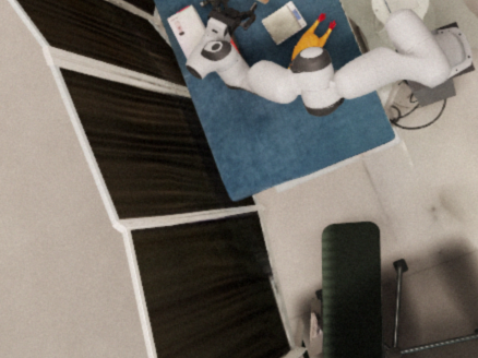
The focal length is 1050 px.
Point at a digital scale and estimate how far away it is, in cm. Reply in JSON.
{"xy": [277, 26], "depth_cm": 364.0}
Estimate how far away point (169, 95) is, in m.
3.779
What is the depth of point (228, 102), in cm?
369.5
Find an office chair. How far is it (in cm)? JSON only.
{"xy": [348, 290], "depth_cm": 376.4}
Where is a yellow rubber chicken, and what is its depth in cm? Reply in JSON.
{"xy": [312, 39], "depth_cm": 355.2}
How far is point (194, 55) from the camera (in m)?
3.466
